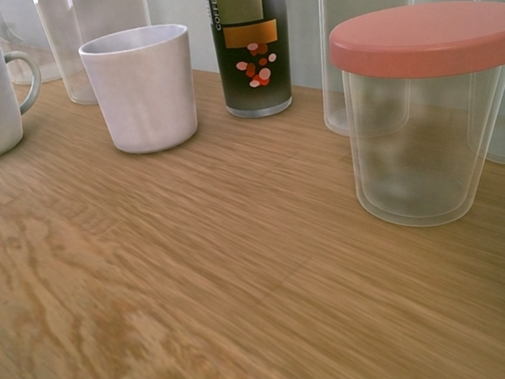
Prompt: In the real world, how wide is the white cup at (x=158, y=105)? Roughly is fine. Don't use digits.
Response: Seven centimetres.

